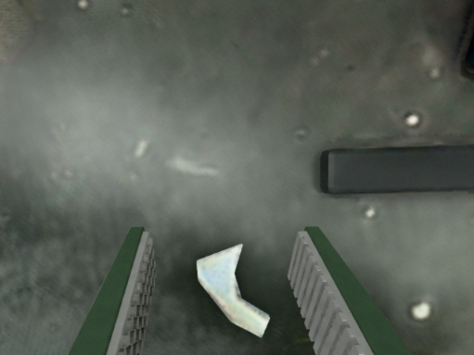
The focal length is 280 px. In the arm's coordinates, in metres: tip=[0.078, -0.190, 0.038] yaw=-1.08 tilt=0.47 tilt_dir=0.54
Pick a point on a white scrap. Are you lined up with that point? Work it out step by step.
White scrap: pixel (224, 277)
Spot straight below the gripper: (218, 232)
Gap right in the picture ≈ 0.003 m
Gap up in the picture ≈ -0.023 m
Picture right, in the arm's axes = (cos(yaw), sin(yaw)) = (cos(-1.08), sin(-1.08)) = (0.471, -0.882)
Picture up, in the arm's axes = (-sin(yaw), cos(yaw)) = (0.882, 0.471)
Move = gap right × picture right + gap up × picture up = 0.003 × (0.471, -0.882) + (-0.023) × (0.882, 0.471) = (-0.019, -0.013) m
Goal = tip + move = (0.078, -0.190) + (-0.019, -0.013) = (0.059, -0.203) m
Distance to move = √((-0.019)² + (-0.013)²) = 0.023 m
Lined up (within 0.02 m)? 0.023 ≥ 0.02, so no
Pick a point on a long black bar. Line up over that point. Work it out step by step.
Long black bar: pixel (359, 177)
Spot straight below the gripper: (218, 232)
Gap right in the picture ≈ 0.065 m
Gap up in the picture ≈ 0.029 m
Picture right, in the arm's axes = (cos(yaw), sin(yaw)) = (cos(-1.08), sin(-1.08)) = (0.471, -0.882)
Picture up, in the arm's axes = (-sin(yaw), cos(yaw)) = (0.882, 0.471)
Move = gap right × picture right + gap up × picture up = 0.065 × (0.471, -0.882) + 0.029 × (0.882, 0.471) = (0.056, -0.044) m
Goal = tip + move = (0.078, -0.190) + (0.056, -0.044) = (0.134, -0.234) m
Distance to move = √(0.056² + (-0.044)²) = 0.071 m
Lined up already (within 0.02 m)? 0.071 ≥ 0.02, so no
